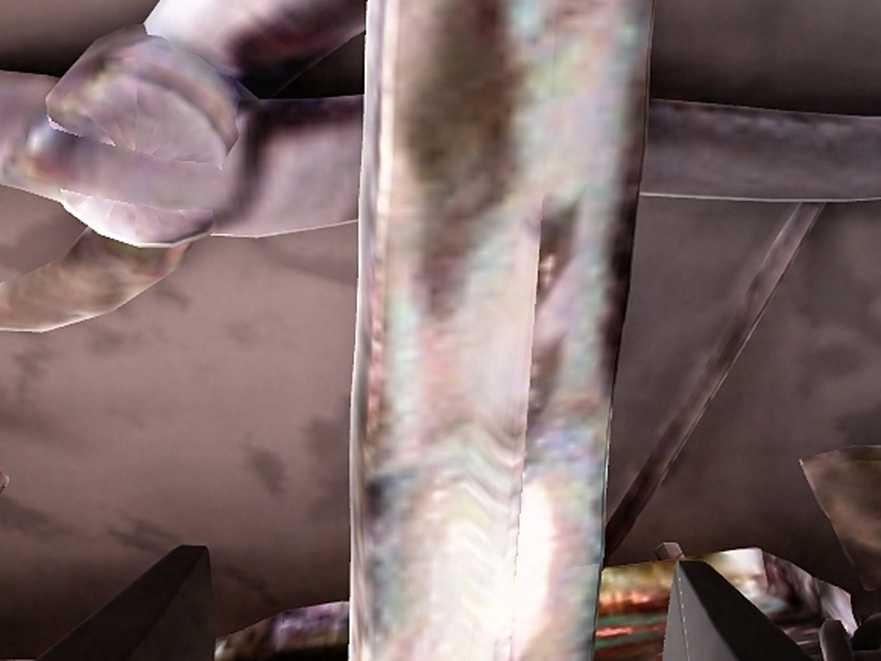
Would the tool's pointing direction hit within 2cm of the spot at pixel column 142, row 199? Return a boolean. false
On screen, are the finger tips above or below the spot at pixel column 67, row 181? The finger tips appear below the spot at pixel column 67, row 181 in the picture.
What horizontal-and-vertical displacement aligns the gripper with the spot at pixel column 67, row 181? 3.8cm left and 3.7cm up, then it's aligned.
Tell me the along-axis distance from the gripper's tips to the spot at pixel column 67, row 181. Something like 1.9cm.
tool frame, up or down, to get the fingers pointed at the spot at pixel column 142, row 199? Go up.
